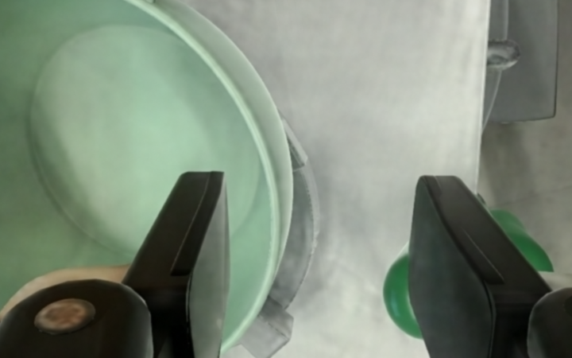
Q: If you stretched a string from the spot at pixel (209, 311) straight to the spot at pixel (82, 225), how long would it be in inches?
A: 6.0 inches
Q: How far from the camera would you say the spot at pixel (84, 80) is in inches?
A: 7.5 inches
Q: What's the distance to the spot at pixel (82, 225) from the camera position in inches?
A: 8.3 inches
Q: Out of the spot at pixel (558, 262) and the spot at pixel (209, 311), which is closer in?
A: the spot at pixel (209, 311)
Q: Checking: how far is the spot at pixel (1, 296) from my camera right now in inches?
A: 7.5 inches
Q: Depth to the spot at pixel (450, 5), please. In inches, please.
A: 7.7 inches
Q: depth of the spot at pixel (176, 107)
In inches, please.
A: 7.3 inches
